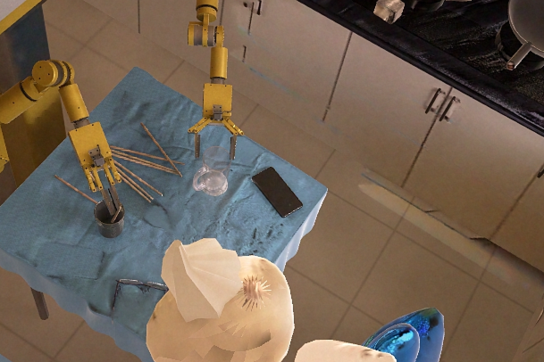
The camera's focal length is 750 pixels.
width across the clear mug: 0.3 ft
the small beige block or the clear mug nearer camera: the clear mug
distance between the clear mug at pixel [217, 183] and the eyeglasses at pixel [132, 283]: 1.2 ft
